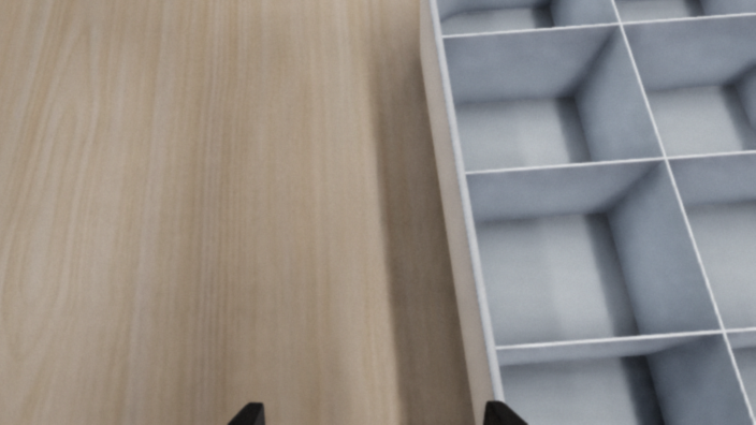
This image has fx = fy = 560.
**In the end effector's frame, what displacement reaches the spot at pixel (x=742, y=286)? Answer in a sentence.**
It's 6.2in right, 1.6in down and 4.9in forward.

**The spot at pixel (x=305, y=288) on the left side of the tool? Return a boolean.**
True

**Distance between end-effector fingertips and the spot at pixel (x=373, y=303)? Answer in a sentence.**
It measures 5.4in.

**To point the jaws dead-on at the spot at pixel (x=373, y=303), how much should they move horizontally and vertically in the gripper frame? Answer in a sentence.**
Shift 0.1in right and 2.1in down.

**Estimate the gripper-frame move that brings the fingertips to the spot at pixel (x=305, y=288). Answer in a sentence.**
It's 1.0in left, 1.9in down and 5.1in forward.

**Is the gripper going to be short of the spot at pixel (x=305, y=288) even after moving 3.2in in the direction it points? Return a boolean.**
True

